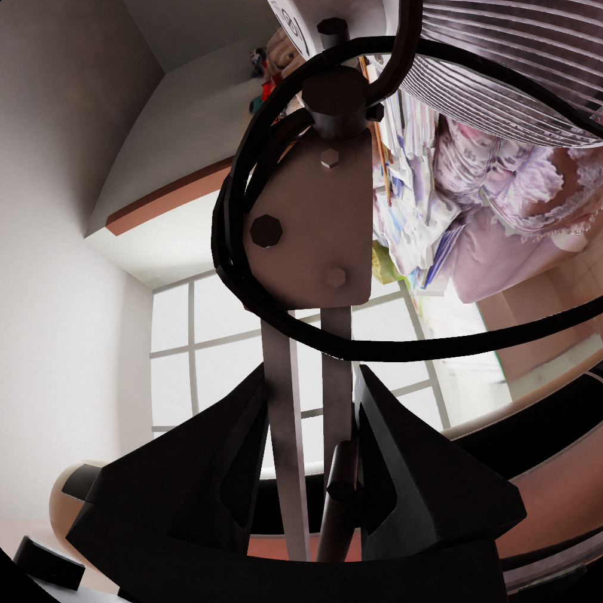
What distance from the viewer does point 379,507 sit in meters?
0.073

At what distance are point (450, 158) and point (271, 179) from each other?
443 mm

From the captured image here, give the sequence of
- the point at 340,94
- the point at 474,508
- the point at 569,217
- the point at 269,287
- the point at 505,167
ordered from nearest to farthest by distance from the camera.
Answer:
the point at 474,508 < the point at 340,94 < the point at 269,287 < the point at 505,167 < the point at 569,217

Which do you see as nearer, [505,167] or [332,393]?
[332,393]

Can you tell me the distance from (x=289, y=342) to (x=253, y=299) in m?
0.019

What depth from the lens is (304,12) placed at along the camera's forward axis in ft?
0.182

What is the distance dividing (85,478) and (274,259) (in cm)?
77.3

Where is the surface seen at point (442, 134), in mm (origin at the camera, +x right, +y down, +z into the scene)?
(230, -265, 359)

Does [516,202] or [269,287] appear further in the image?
[516,202]

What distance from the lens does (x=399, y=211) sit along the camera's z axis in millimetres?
624

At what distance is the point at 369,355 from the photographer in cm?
6.4

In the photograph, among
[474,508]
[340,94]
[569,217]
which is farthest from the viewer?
[569,217]

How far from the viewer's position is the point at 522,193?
368mm

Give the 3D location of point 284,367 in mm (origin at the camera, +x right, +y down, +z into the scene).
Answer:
(-5, 21, 87)

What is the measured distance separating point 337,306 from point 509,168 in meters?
0.464

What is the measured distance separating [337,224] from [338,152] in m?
0.022

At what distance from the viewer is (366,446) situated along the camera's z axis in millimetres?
87

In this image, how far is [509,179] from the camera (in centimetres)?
36.8

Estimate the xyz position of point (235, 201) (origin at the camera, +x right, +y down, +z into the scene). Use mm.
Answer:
(-19, -29, 76)

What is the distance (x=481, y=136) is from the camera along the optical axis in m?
0.288

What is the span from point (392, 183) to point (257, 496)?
0.699m

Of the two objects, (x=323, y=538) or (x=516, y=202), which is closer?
(x=323, y=538)

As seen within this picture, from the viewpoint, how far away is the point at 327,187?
0.247 ft
